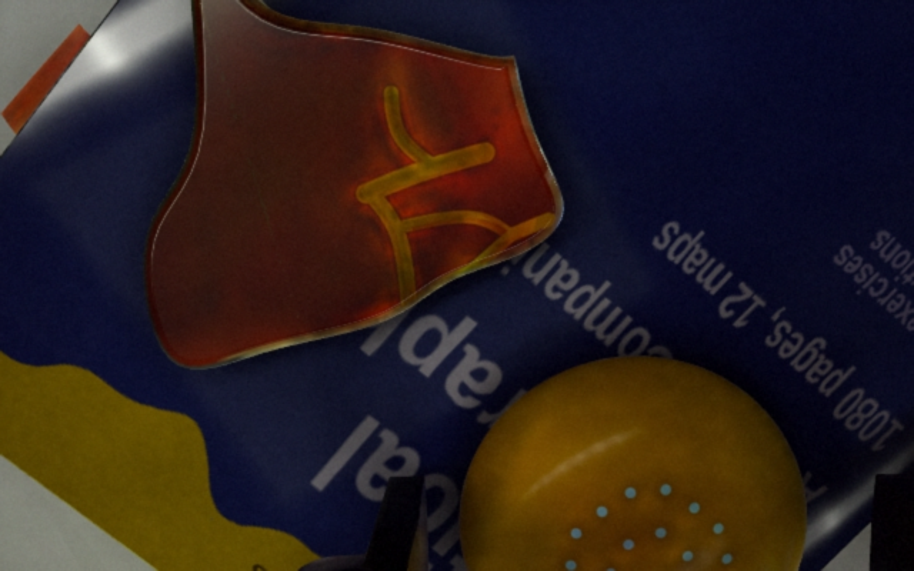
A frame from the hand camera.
Measured along the approach axis, the fingertips are short of the spot at pixel (10,531) by 0.04 m.
The TCP, moving up or down in the tool frame to center on the spot at pixel (10,531), needs to go 0.03 m down.
The sideways correction needed to align the end effector with the spot at pixel (10,531) is 0.16 m left.
